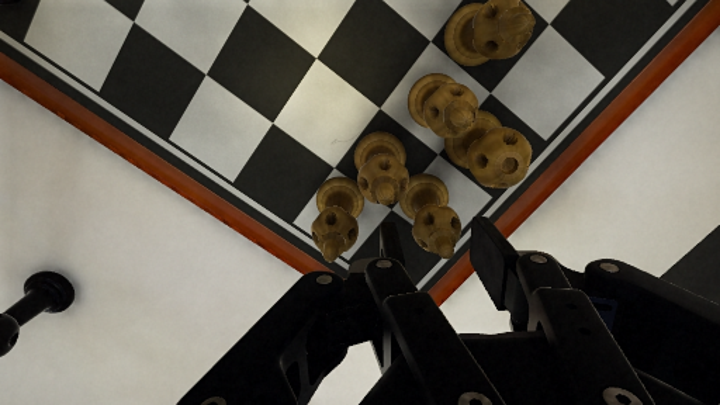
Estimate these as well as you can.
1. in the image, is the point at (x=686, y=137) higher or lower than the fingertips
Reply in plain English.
In the image, the point at (x=686, y=137) appears higher than the fingertips.
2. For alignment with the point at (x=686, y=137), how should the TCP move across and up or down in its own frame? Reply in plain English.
It's 15.1 cm to the right and 3.3 cm up.
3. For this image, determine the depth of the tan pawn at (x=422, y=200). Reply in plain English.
It's about 19.2 cm away.
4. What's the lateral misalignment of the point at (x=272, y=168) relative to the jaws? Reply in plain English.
It's 7.8 cm to the left.
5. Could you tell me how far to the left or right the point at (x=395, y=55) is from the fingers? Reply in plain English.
Around 1.3 cm to the left.
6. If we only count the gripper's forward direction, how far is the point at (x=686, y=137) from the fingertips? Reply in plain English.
Around 5.9 cm forward.
